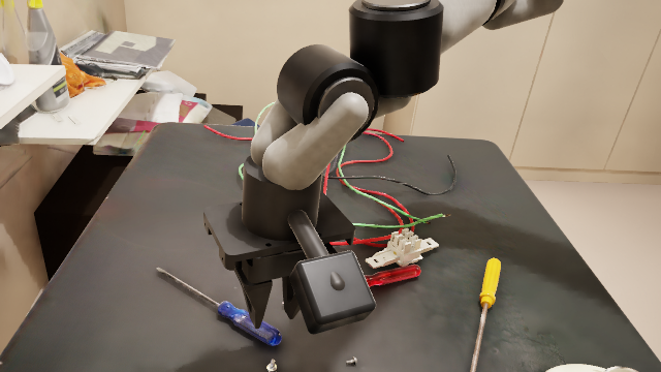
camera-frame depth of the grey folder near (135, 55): 155.7 centimetres
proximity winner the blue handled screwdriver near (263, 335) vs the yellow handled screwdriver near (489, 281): the blue handled screwdriver
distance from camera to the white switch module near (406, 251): 60.4 centimetres
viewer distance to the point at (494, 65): 215.2 centimetres
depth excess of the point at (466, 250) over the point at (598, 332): 10.9 centimetres
